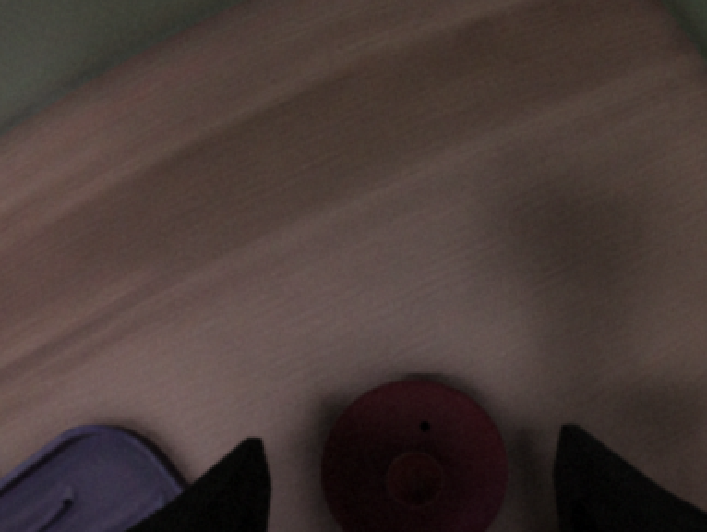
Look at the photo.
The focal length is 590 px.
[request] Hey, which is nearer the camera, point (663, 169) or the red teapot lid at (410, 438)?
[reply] red teapot lid at (410, 438)
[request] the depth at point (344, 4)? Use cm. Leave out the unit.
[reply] 17.6
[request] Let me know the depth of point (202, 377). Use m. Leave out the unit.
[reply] 0.153
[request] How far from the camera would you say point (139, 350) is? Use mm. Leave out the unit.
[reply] 156
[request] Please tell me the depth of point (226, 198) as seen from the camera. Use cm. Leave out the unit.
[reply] 16.4
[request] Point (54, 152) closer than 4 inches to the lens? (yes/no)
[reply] no
